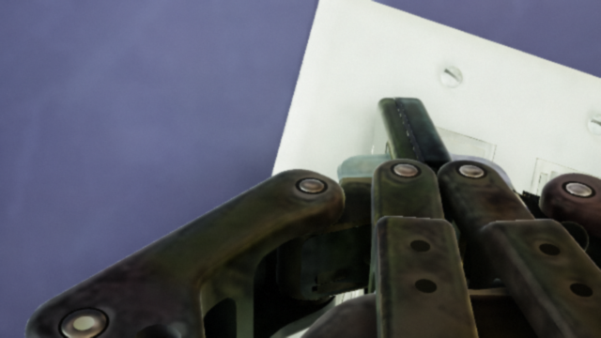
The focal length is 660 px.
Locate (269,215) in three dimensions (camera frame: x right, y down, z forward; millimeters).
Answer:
(-5, 8, 109)

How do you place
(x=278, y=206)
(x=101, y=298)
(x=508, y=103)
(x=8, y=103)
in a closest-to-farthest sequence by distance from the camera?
(x=101, y=298) → (x=278, y=206) → (x=8, y=103) → (x=508, y=103)

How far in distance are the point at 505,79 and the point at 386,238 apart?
105 millimetres

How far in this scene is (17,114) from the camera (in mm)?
162

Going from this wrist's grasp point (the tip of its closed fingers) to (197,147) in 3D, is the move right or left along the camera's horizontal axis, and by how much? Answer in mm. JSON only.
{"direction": "left", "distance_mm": 51}

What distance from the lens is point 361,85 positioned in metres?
0.177

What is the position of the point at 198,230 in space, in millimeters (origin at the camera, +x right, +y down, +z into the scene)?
(-16, 10, 104)

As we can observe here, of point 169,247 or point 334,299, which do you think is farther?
point 334,299

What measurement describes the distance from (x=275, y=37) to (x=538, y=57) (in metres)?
0.076

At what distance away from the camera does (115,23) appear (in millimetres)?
170

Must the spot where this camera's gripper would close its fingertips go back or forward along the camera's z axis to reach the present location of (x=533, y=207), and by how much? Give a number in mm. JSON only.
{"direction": "back", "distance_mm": 36}

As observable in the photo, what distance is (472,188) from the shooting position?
0.389 feet

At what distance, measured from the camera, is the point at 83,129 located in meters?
0.165

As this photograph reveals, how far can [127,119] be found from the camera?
168 millimetres

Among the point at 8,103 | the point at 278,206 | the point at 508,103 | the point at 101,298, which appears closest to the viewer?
the point at 101,298

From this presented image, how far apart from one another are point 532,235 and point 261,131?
9.1 cm

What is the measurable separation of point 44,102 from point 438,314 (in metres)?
0.119

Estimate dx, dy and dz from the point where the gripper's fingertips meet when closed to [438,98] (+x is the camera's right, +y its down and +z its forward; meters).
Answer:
(0.013, -0.010, 0.012)

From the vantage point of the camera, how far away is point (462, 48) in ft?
0.604

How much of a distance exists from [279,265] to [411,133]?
0.043 meters

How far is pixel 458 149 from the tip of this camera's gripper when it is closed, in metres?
0.020

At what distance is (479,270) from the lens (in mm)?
106

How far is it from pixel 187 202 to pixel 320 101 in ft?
0.142

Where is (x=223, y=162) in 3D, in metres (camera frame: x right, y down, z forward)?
(-0.020, -0.002, 0.172)

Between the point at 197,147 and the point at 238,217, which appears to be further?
the point at 197,147

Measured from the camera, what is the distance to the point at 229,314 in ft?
0.351
